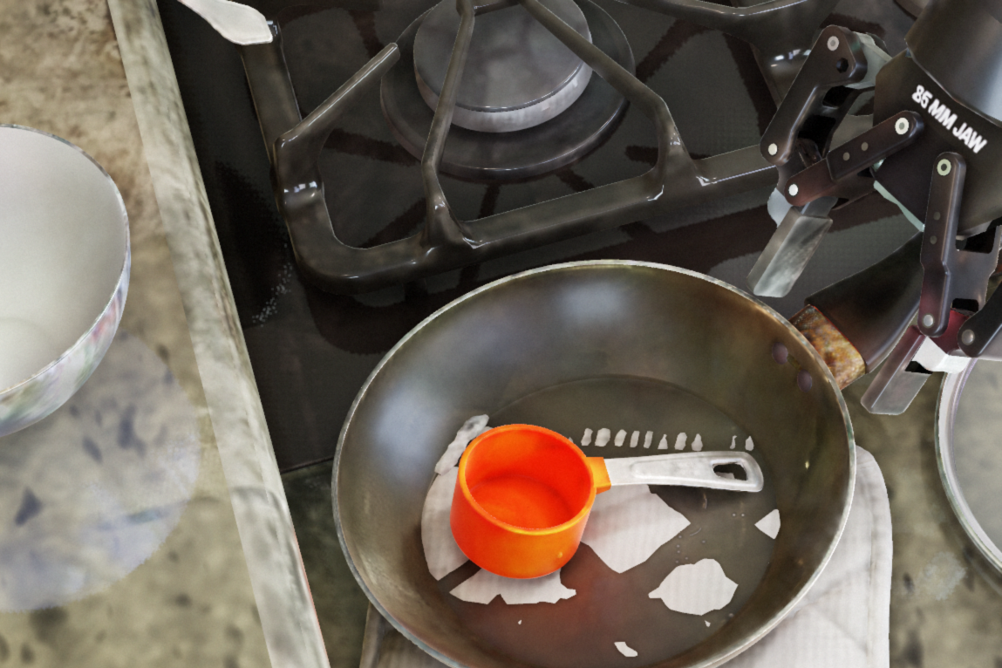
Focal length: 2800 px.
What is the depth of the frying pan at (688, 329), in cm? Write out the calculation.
Actual size ≈ 20.2 cm
Opposite edges: (332, 502), (855, 456)
Size in pixels = √((855 − 332)² + (502 − 456)²) = 525 px
Depth = focal length × actual size / size in pixels = 2800 × 20.2 / 525 = 107.7 cm
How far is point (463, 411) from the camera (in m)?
1.134
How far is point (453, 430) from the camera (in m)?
1.131
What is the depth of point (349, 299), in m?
1.189
